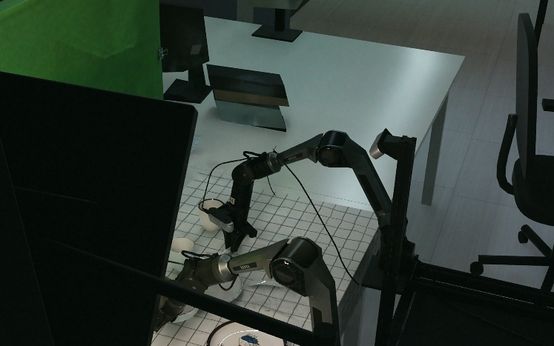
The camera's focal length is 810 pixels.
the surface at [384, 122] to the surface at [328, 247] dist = 86 cm.
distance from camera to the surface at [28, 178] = 101 cm.
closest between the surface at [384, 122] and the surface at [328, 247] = The surface at [328, 247].
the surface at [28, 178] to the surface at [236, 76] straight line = 191 cm.
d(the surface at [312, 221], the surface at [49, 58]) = 95 cm.
